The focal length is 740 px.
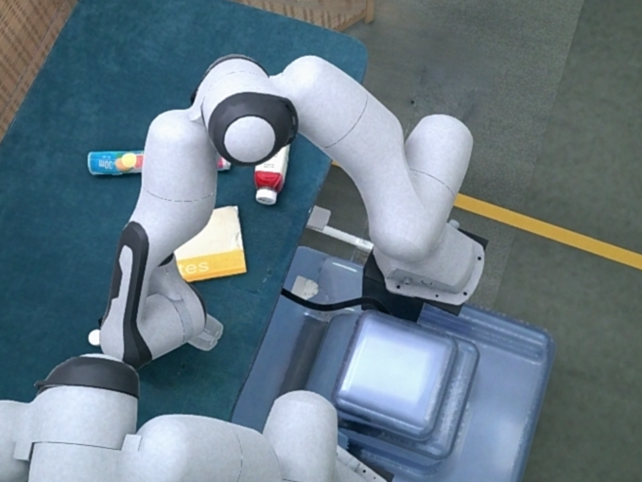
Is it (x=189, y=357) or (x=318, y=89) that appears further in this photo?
(x=189, y=357)

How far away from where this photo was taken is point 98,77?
5.542 feet

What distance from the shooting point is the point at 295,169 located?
1595 millimetres

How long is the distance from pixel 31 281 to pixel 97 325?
17.4 centimetres

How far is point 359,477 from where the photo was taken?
131.4 cm

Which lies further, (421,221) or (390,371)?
(390,371)

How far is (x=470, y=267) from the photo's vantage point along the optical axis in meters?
1.45

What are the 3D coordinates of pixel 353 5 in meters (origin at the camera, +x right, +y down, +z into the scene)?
(0.106, -0.772, 2.443)

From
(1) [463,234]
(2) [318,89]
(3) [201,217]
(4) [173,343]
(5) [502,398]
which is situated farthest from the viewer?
(5) [502,398]

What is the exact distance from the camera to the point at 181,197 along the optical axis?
3.499 ft

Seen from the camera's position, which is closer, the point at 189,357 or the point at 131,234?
the point at 131,234

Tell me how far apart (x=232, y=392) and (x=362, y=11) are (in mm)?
1532

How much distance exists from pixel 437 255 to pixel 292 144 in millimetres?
425

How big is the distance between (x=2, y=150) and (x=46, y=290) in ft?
1.14

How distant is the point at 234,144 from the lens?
0.98m

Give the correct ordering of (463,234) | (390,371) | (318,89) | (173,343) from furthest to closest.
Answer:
(463,234) → (390,371) → (173,343) → (318,89)

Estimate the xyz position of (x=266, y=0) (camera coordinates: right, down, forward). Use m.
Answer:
(-0.158, -0.691, 2.145)

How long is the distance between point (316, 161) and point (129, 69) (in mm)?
487

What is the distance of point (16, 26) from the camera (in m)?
2.01

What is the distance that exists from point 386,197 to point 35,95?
0.96 meters

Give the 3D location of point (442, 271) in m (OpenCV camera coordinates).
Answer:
(0.231, 0.058, 1.415)

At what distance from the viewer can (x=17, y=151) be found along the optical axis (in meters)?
1.64

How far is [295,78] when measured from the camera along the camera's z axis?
1031 millimetres
